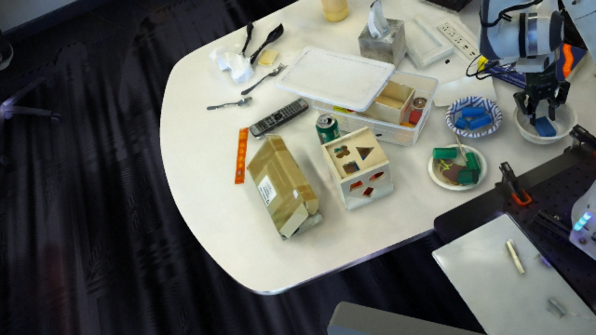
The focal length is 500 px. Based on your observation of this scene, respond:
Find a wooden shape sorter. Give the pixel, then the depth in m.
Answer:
(344, 158), 1.299 m

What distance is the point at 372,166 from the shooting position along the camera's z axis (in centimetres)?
126.4

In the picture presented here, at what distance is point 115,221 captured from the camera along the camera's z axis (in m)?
2.491

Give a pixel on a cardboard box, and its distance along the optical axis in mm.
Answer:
(270, 167), 1382 mm

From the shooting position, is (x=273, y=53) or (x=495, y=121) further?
(x=273, y=53)

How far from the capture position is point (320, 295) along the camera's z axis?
2.025 meters

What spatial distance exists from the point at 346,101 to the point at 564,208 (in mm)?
622

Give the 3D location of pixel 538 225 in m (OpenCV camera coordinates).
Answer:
(0.505, 0.122, 1.038)

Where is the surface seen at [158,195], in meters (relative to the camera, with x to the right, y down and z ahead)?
(-0.710, 0.145, 2.526)

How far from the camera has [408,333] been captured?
19.12 inches

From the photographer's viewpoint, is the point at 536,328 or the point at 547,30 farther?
the point at 547,30

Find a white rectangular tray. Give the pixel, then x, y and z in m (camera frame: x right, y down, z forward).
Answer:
(426, 42), at (0.428, -0.415, 1.642)

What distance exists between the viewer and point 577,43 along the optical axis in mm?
1461

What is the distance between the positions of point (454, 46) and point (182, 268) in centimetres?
148.3

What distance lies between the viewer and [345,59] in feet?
5.055

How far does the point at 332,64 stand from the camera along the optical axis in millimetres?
1538

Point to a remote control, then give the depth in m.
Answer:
[267,127], 1.572 m

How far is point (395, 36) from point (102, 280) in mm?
1711

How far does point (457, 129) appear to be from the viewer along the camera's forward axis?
1384mm

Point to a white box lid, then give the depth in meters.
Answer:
(312, 69), 1.547 meters

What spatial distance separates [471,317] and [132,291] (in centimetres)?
144.6

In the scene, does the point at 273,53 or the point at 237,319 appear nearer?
the point at 273,53
